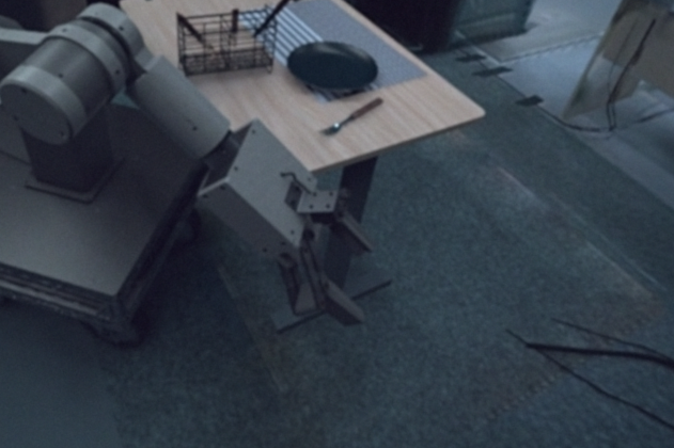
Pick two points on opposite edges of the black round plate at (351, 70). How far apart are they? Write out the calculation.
Actual size ≈ 21.0 cm
Edge pixels: (287, 66), (377, 66)
Size in the image = 377 - 287 = 90 px
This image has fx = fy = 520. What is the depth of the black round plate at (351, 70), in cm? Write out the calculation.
Depth = focal length * actual size / size in the image = 520 * 21.0 / 90 = 121.3 cm
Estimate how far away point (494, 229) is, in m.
1.782
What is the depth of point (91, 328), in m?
1.347
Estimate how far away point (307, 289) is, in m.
0.486
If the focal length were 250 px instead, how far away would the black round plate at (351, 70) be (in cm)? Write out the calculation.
Depth = focal length * actual size / size in the image = 250 * 21.0 / 90 = 58.3 cm
